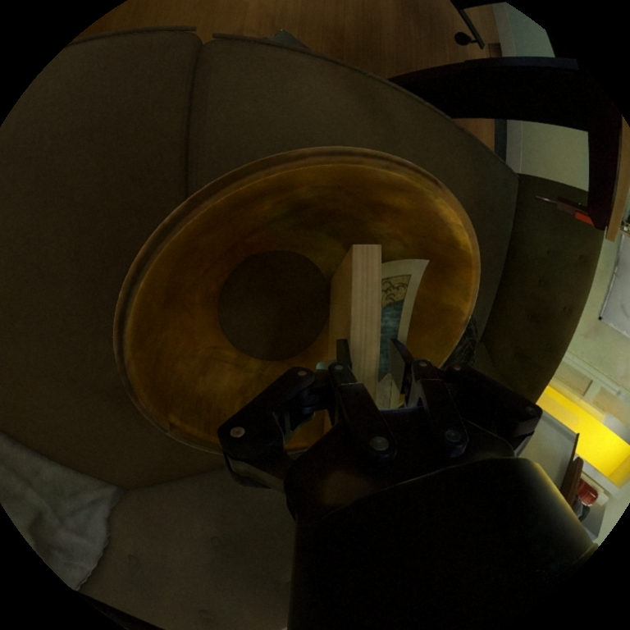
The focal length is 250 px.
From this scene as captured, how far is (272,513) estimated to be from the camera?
334 millimetres

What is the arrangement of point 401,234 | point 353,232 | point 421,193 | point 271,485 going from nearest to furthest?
point 271,485
point 421,193
point 401,234
point 353,232

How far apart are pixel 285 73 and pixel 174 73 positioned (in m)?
0.10

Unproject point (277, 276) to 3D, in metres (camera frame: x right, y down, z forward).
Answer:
(-0.037, -0.038, 0.250)

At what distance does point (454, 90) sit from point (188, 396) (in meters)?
0.60

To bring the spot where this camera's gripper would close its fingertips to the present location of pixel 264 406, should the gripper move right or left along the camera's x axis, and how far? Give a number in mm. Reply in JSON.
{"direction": "left", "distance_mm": 55}

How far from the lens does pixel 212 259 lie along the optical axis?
198mm

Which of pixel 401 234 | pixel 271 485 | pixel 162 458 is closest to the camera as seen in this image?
pixel 271 485

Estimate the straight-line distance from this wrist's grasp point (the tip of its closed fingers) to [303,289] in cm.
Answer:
12.2

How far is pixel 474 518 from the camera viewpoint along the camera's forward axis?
0.98 inches

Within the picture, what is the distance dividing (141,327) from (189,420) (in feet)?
0.33

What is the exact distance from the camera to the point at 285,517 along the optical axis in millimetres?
335

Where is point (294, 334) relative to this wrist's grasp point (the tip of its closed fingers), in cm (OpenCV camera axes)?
(-5.9, -0.3, 12.0)

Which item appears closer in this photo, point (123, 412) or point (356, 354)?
point (356, 354)

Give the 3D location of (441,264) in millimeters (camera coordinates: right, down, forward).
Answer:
(111, -44, 200)

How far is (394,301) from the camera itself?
0.17 m

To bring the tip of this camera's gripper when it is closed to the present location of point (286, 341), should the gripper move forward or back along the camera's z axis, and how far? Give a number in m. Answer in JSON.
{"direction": "forward", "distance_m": 0.120}

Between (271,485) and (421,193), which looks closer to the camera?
(271,485)

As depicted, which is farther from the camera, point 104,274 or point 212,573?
point 212,573

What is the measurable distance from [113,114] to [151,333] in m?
0.18

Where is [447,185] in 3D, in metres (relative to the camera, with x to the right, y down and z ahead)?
(0.206, -0.201, 0.320)

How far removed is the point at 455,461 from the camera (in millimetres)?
63

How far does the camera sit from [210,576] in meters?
0.22

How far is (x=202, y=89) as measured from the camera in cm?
14.0

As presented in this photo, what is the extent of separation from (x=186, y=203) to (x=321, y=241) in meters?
0.18

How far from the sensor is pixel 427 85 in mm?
297

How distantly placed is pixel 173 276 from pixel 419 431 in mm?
176
